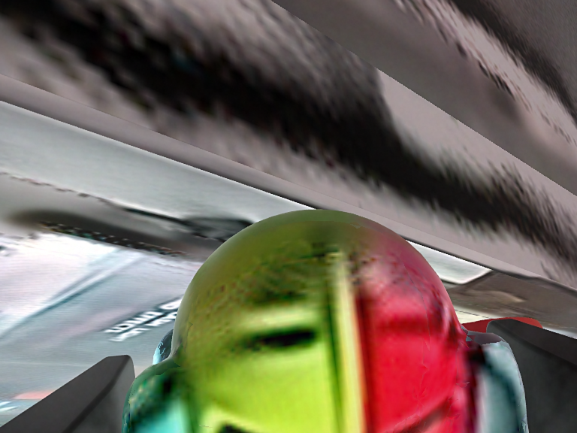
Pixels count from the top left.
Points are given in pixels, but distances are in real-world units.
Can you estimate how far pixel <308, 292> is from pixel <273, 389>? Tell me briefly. It's about 0.5 in.
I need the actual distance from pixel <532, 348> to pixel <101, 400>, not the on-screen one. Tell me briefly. Around 2.4 in, point to point.
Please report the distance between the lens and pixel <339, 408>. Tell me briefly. It's 3.1 in away.
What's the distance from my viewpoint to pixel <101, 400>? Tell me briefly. I'd say 3.3 in.
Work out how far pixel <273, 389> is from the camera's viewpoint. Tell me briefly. Maybe 3.1 in.
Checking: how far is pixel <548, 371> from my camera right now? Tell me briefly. It's roughly 3.5 in from the lens.
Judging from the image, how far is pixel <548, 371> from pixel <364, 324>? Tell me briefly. Looks like 1.1 in.
